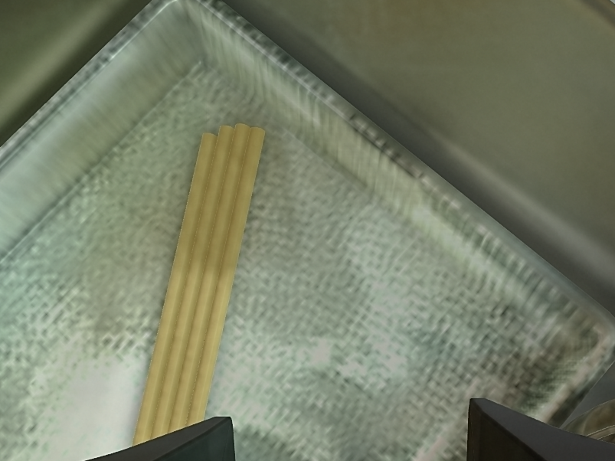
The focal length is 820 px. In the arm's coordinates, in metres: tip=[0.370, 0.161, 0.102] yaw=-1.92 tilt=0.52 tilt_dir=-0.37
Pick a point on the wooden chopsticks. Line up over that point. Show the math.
Wooden chopsticks: at (212, 336)
Spot straight below the gripper: (368, 433)
Offset right in the picture ≈ -0.059 m
Offset up in the picture ≈ 0.037 m
Picture right, in the arm's axes = (cos(yaw), sin(yaw)) = (cos(-1.92), sin(-1.92)) = (-0.342, -0.940)
Picture up, in the arm's axes = (-sin(yaw), cos(yaw)) = (0.940, -0.342)
Move = offset right * picture right + offset up * picture up = -0.059 * (-0.342, -0.940) + 0.037 * (0.940, -0.342) = (0.055, 0.043) m
Goal = tip + move = (0.370, 0.161) + (0.055, 0.043) = (0.425, 0.204) m
Distance to move = sqrt(0.055^2 + 0.043^2) = 0.070 m
Lined up to begin with (within 0.02 m)? 0.070 >= 0.02, so no
